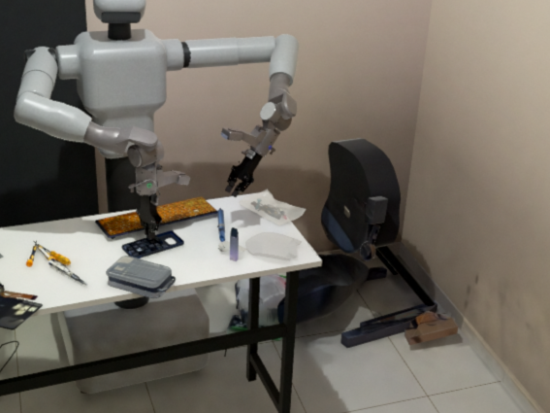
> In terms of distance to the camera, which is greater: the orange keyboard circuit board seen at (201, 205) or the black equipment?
The black equipment, it's more distant.
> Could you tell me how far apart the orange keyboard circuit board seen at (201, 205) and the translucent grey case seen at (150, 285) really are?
About 0.5 m.
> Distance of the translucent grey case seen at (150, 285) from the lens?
The camera is 2.2 m from the translucent grey case seen at (150, 285).
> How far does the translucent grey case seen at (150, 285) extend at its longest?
Looks like 0.2 m.
